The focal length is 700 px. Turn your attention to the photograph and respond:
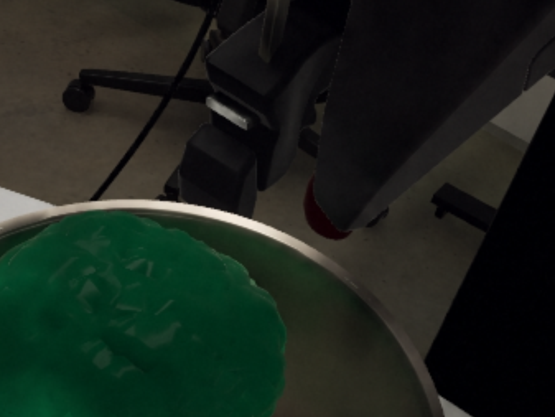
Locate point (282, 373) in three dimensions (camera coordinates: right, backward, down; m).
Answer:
(0.001, -0.118, 0.028)

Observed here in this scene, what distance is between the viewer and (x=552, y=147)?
249 millimetres

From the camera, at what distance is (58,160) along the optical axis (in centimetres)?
139.5

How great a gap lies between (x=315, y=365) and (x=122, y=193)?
48.91 inches

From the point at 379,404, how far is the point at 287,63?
0.106 meters

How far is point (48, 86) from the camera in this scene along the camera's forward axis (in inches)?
62.66

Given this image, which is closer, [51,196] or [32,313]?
[32,313]

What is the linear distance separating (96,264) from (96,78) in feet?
4.723

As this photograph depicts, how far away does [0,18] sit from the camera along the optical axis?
178.3cm

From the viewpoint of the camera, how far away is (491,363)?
0.305 meters

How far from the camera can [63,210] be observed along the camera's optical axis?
0.449ft

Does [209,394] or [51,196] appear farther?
[51,196]

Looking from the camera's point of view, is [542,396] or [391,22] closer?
[391,22]

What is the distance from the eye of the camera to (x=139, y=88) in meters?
1.492

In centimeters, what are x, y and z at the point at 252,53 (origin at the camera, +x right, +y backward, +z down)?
(-0.7, -20.1, -4.3)

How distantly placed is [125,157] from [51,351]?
316 millimetres

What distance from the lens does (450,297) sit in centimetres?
130.2

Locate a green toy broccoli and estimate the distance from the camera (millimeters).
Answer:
(163, 381), 106 millimeters
